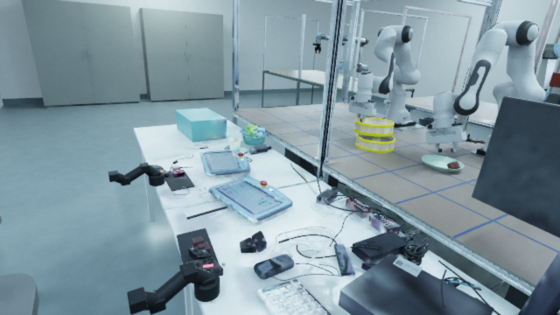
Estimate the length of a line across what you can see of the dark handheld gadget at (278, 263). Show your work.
Physical span ~ 12.3 cm
Edge pixels: (255, 273), (292, 259)
Apparent span = sqrt((292 - 255)**2 + (273 - 259)**2) = 40 px
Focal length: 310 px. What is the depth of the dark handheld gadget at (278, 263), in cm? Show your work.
Distance from the camera = focal length * physical span / apparent span = 310 * 12.3 / 40 = 95.3 cm
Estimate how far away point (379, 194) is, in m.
1.278
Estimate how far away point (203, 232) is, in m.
1.100
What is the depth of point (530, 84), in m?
1.520
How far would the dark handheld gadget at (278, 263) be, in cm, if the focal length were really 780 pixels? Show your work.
Distance from the camera = focal length * physical span / apparent span = 780 * 12.3 / 40 = 239.8 cm
